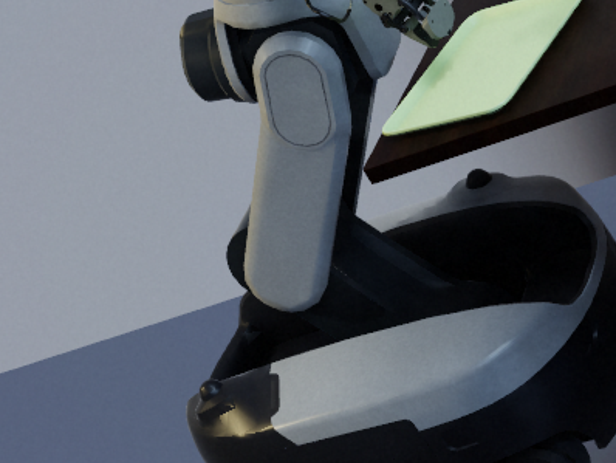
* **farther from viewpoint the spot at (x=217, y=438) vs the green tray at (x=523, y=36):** The spot at (x=217, y=438).
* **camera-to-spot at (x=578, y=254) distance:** 333 cm.
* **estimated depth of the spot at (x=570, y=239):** 333 cm.
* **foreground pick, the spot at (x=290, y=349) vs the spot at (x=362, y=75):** The spot at (x=362, y=75).
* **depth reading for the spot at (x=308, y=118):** 304 cm.
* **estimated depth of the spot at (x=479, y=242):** 340 cm.
